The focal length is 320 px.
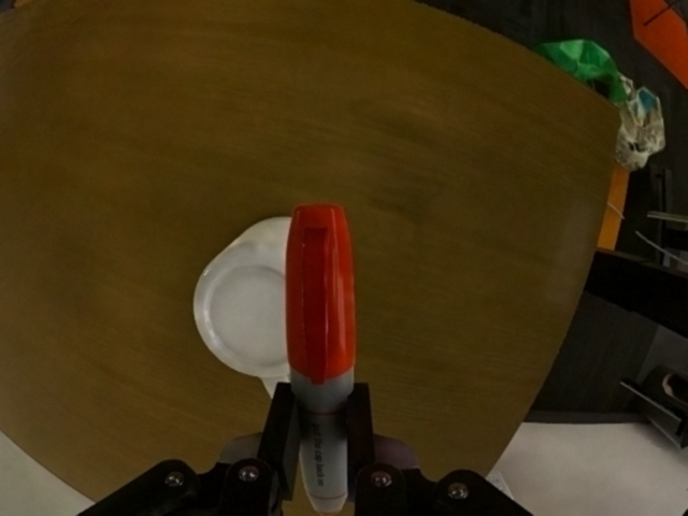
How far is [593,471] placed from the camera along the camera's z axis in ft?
2.254

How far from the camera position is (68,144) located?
0.729 feet

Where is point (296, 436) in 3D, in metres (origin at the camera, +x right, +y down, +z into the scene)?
(-0.016, 0.059, 0.094)

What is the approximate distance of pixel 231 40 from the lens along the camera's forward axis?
0.211 meters

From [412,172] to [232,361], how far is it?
0.180 metres

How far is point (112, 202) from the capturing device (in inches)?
9.19

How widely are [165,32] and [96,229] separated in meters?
0.193

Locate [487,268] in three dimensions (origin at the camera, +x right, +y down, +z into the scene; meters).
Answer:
(0.118, 0.008, 0.244)

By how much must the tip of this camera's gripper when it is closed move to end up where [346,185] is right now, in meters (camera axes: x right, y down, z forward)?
(0.009, -0.108, 0.123)

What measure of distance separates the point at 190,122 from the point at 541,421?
1435mm

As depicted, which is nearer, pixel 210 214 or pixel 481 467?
pixel 210 214

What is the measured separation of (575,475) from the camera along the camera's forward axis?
674mm

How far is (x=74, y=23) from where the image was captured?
7.73 inches

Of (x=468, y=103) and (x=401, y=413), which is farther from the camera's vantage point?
(x=401, y=413)

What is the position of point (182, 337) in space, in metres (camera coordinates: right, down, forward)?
(-0.144, 0.070, 0.254)

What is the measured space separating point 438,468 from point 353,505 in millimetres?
109

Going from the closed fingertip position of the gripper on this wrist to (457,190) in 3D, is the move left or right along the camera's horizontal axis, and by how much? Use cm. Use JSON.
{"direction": "right", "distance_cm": 9.5}

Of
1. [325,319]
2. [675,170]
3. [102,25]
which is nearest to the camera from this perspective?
[325,319]

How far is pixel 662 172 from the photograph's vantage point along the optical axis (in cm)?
86.9

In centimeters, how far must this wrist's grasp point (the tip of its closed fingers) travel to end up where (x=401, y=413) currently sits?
19.0

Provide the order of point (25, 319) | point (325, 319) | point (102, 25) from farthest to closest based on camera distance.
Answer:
point (25, 319) → point (102, 25) → point (325, 319)

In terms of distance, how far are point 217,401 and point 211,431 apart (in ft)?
0.144

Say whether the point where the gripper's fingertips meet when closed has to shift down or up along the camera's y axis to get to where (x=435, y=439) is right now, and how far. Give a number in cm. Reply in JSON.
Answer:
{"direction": "down", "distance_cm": 12.6}

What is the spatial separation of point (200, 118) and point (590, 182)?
0.349 metres

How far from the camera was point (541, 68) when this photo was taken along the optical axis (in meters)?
0.214

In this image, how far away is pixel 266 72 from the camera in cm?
21.7
